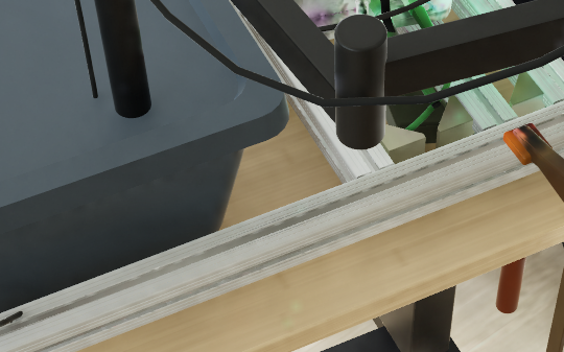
i need the depth for point [307, 157]
Answer in feet. Roughly is fine. Tell me briefly.
Its depth is about 4 feet.
How far does the camera sit from point [535, 211] (feet)? Roughly is fine. Tell me briefly.
Approximately 4 feet.
Which lies at the greater depth: point [446, 280] or point [493, 44]? Tell me briefly.
I think point [446, 280].
